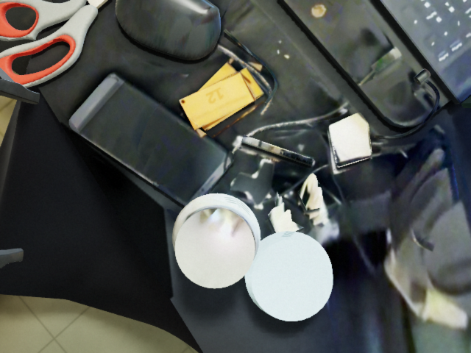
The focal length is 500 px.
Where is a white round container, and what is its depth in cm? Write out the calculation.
Location: (283, 290)
Endpoints: (273, 316), (310, 236)
Apparent span = √((310 - 273)² + (316 - 236)²) = 88 px
Real span ≈ 8.2 cm
Distance = focal length · real span / apparent span = 500 · 8.2 / 88 = 46.6 cm
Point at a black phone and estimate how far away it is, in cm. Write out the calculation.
Location: (165, 148)
Endpoints: (89, 96), (214, 184)
Apparent span = √((214 - 89)² + (184 - 96)²) = 153 px
Real span ≈ 15.5 cm
Distance = focal length · real span / apparent span = 500 · 15.5 / 153 = 50.7 cm
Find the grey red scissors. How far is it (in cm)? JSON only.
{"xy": [76, 30], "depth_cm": 50.0}
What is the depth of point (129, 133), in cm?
50.4
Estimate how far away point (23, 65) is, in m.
1.228
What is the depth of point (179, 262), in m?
0.407
